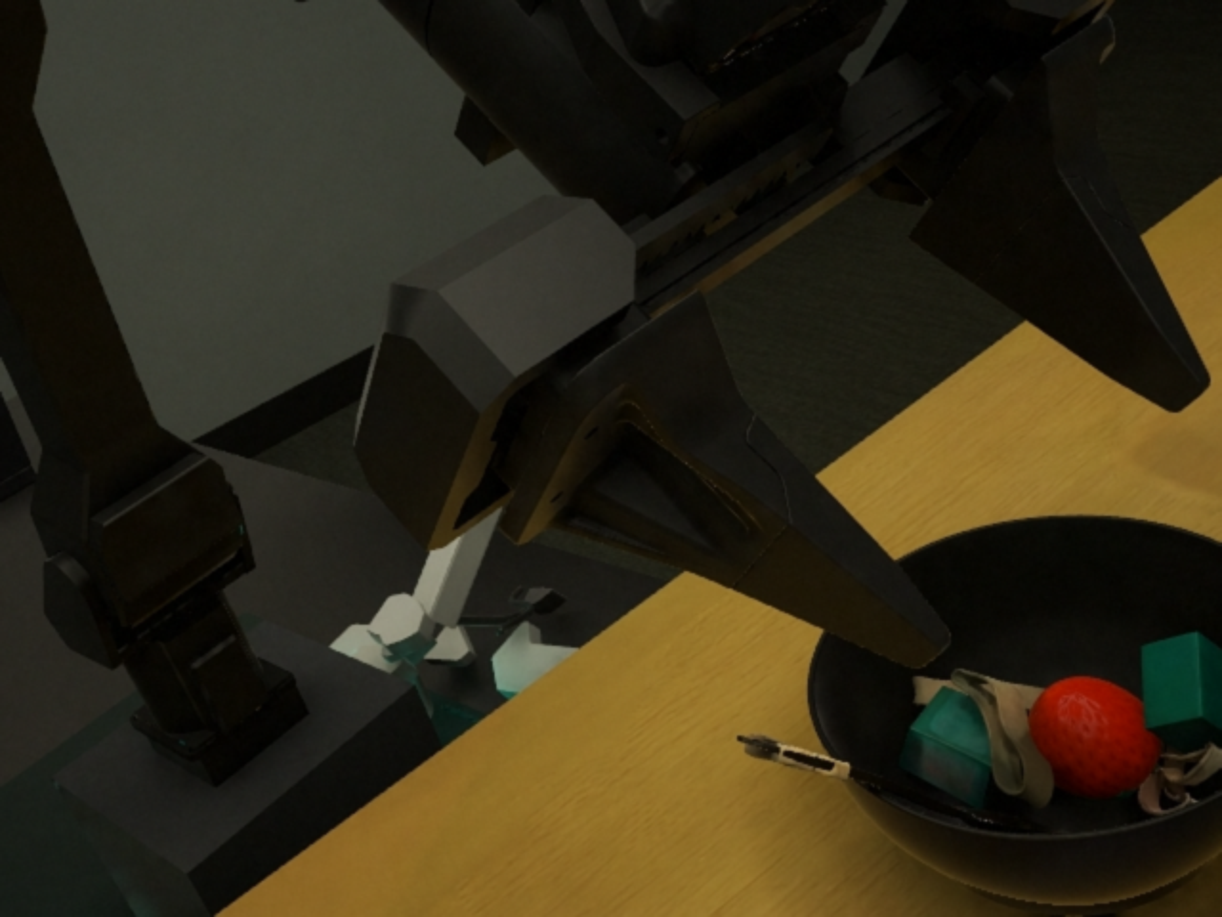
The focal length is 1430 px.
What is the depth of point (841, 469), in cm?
77.5
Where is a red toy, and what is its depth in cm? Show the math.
Position in the image: (1102, 726)
Edges: (1066, 678), (1125, 798)
Span in pixels = √((1125 - 1066)² + (798 - 678)²) = 134 px
Real span ≈ 4.6 cm
Distance from the camera = focal length · real span / span in pixels = 1430 · 4.6 / 134 = 49.1 cm
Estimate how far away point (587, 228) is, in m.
0.230
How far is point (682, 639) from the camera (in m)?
0.683
